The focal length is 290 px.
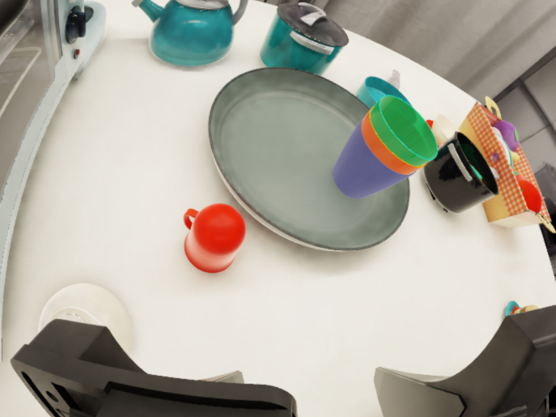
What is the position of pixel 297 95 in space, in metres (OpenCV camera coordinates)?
(0.024, -0.154, 0.372)

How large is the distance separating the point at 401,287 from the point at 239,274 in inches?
7.53

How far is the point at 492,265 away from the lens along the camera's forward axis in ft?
1.330

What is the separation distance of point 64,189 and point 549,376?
320 mm

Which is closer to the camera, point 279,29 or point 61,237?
point 61,237

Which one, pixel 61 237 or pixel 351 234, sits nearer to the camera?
pixel 61 237

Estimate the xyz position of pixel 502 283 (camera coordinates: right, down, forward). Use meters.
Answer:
(0.412, 0.129, 0.400)

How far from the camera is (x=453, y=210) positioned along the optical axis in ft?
1.237

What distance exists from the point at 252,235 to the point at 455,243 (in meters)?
0.320

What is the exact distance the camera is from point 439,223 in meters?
0.386

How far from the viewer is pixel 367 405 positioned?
225mm

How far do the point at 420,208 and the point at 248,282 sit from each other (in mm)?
277

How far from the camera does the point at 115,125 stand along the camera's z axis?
0.866 ft

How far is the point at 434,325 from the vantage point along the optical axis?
298mm

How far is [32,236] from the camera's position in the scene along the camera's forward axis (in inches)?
7.39

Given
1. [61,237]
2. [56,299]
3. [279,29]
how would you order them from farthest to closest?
[279,29]
[61,237]
[56,299]

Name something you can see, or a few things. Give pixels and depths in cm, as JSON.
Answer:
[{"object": "black pot", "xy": [468, 193], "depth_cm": 34.3}, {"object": "large grey-green dish", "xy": [294, 133], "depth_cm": 33.9}, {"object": "green cup", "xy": [419, 143], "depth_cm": 27.8}, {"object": "teal kettle", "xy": [176, 27], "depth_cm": 29.0}, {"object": "orange cup", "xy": [366, 126], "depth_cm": 25.3}, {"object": "blue cup", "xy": [368, 172], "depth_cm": 26.8}]

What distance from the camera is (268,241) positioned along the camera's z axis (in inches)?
10.61
